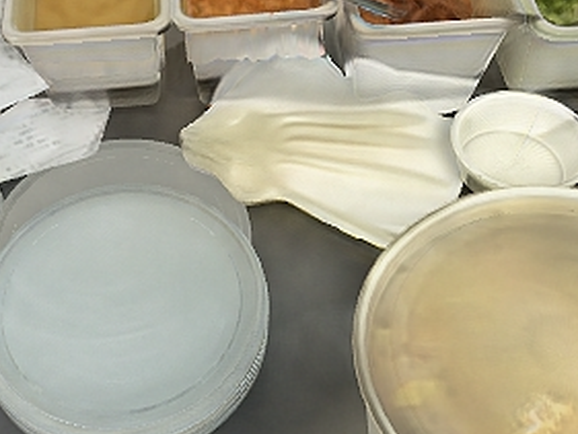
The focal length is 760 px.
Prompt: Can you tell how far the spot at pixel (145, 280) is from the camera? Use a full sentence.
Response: The image puts the spot at pixel (145, 280) at a depth of 14.2 inches.

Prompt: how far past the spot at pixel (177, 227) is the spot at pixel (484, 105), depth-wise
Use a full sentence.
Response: How much farther the spot at pixel (484, 105) is than the spot at pixel (177, 227) from the camera: 2.7 inches.

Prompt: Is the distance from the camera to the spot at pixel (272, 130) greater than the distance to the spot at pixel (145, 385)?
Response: Yes.

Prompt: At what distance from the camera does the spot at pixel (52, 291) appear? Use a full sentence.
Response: The distance from the camera to the spot at pixel (52, 291) is 14.0 inches.

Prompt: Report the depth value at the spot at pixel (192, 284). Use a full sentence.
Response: The distance between the lens and the spot at pixel (192, 284) is 14.2 inches.

